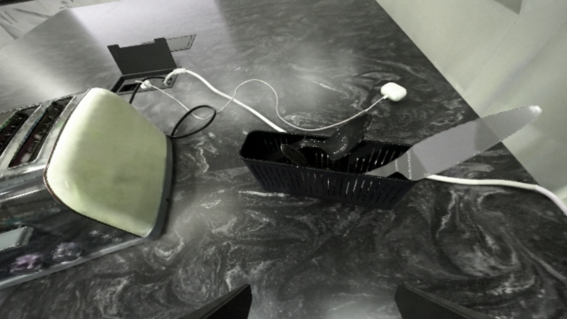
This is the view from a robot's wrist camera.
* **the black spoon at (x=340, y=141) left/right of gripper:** right
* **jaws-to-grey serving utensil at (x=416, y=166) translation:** 13.3cm right, then 0.2cm up, then 16.3cm forward
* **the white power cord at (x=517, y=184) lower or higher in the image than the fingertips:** higher
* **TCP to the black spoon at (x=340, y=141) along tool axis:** 19.9cm
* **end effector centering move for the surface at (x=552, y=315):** 30.9cm right, then 17.1cm down
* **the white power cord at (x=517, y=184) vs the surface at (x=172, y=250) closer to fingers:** the surface at (x=172, y=250)
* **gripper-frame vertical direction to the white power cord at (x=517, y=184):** down
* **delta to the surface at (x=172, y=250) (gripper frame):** 24.3cm left, then 16.2cm down, then 18.2cm forward
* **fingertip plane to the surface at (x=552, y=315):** 8.2cm
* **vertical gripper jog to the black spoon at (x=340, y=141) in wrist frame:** 2.7cm up
